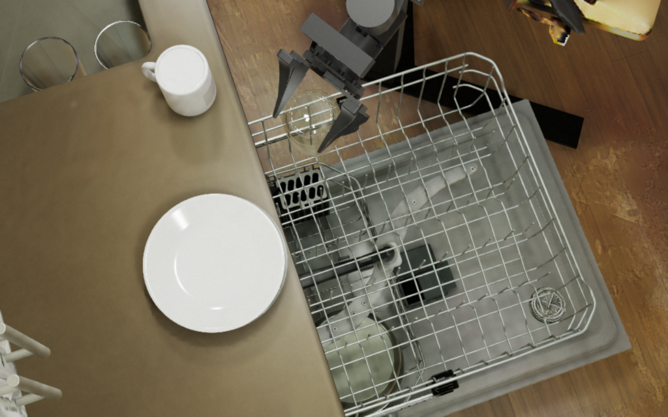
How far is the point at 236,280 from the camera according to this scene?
4.932ft

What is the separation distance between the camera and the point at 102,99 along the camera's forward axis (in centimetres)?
160.2

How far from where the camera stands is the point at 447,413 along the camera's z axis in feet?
7.160

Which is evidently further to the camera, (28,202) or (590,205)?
(590,205)

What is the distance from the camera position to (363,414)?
6.985ft

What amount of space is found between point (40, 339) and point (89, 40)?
2.033 feet

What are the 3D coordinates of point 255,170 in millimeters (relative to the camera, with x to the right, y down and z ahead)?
(-119, -58, 1572)

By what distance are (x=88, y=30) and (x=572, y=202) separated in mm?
1226

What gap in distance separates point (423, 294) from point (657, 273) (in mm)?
612

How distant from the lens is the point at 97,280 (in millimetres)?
1534

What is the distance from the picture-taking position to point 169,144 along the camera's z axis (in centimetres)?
158.3

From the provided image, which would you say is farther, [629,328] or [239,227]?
[629,328]

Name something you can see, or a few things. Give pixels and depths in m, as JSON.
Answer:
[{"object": "white plate", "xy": [219, 274], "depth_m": 1.505}, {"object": "dishwasher rack", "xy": [391, 230], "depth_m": 1.905}, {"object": "white mug", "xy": [186, 92], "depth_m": 1.499}]

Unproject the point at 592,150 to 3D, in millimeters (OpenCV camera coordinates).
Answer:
(629, -140, 2526)

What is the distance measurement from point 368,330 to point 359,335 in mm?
22

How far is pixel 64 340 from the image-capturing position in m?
1.514

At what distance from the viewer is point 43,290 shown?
5.024 ft

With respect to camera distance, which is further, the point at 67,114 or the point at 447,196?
the point at 447,196
